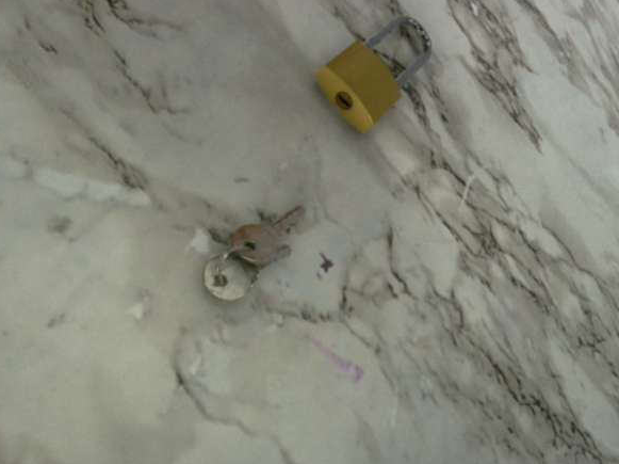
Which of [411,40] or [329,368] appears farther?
[411,40]

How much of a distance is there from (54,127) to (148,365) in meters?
0.072

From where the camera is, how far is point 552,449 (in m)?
0.197

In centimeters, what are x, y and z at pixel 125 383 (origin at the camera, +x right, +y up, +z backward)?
(-4.9, -4.1, -11.9)

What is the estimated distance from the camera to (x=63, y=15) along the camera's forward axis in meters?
0.137

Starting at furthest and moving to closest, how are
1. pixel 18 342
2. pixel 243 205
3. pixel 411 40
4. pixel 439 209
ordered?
pixel 411 40, pixel 439 209, pixel 243 205, pixel 18 342

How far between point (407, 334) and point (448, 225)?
0.057 m

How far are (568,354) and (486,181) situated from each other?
9.5cm

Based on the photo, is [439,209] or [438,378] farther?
[439,209]

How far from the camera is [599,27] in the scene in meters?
0.351

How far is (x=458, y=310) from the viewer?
0.624ft

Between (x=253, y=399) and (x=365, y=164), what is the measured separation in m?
0.102

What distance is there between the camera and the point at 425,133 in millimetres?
210

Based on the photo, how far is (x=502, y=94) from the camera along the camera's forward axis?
9.96 inches

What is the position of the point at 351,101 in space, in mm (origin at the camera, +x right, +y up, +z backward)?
(16, 51, -176)

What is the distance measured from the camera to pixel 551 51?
0.978 ft

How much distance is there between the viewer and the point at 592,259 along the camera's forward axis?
10.08 inches
